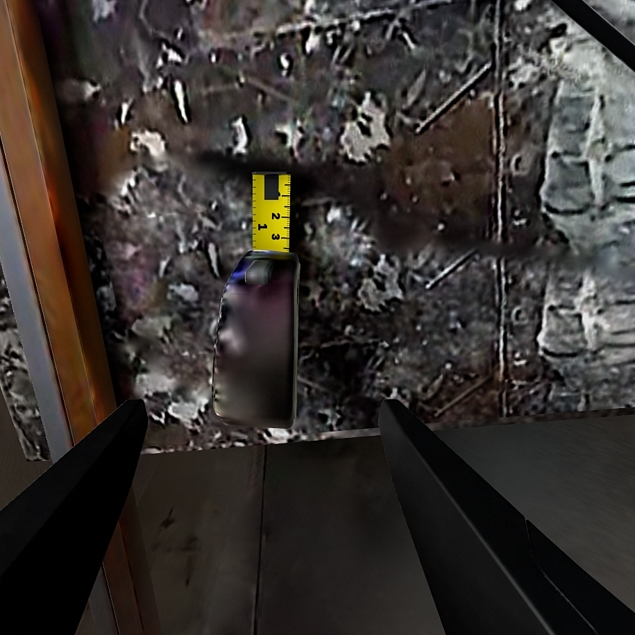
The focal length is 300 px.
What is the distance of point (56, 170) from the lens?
0.362ft

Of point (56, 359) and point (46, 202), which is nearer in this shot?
point (46, 202)

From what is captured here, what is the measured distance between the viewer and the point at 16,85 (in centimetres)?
8.9

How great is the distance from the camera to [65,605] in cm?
6.0

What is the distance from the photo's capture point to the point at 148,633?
0.723 ft

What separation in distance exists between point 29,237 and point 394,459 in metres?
0.171

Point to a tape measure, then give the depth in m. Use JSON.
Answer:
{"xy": [239, 369], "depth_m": 0.109}

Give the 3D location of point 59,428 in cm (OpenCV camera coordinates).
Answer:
(-14.3, 5.7, 15.2)

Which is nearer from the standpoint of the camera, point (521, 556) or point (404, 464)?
point (521, 556)

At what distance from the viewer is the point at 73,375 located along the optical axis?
5.58 inches

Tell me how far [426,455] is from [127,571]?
0.220 metres

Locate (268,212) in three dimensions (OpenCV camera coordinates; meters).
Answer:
(-0.027, -0.054, 0.137)

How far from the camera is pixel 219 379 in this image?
0.109 meters

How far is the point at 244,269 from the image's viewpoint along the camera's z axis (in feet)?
0.411

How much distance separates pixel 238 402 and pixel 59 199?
12.6cm

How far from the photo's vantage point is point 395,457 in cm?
8.8

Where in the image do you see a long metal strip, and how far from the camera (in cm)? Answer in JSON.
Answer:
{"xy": [1, 87], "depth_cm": 8.8}

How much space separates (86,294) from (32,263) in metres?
0.028

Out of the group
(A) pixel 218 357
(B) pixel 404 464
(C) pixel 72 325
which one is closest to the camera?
(B) pixel 404 464
